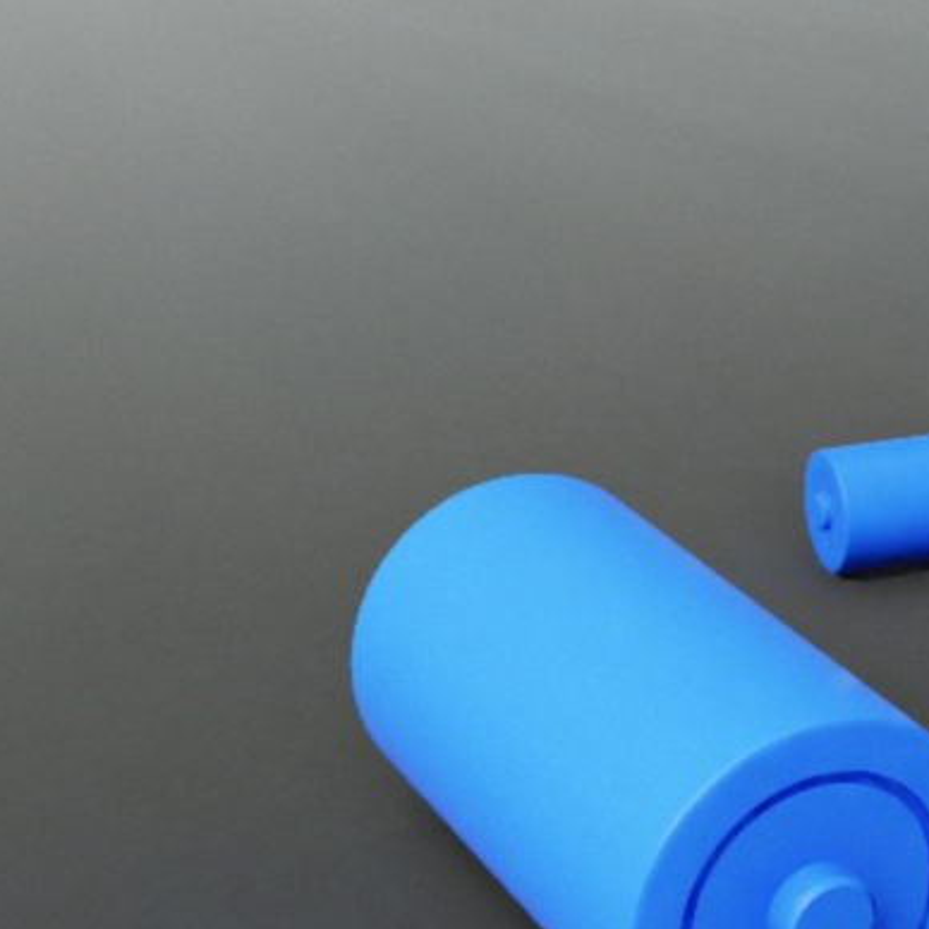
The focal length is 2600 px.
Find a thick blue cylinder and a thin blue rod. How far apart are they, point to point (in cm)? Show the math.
Thick blue cylinder: pixel (585, 630), depth ≈ 21.5 cm
Thin blue rod: pixel (867, 487), depth ≈ 29.5 cm
Difference in the image plane ≈ 3.3 cm
Depth difference = 29.5 - 21.5 = 8.0 cm
Straight-line distance = √(difference in the image plane² + depth difference²) = √(3.3² + 8.0²) = 8.7 cm
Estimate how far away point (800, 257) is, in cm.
41.1
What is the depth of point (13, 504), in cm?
32.4
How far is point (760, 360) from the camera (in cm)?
36.8
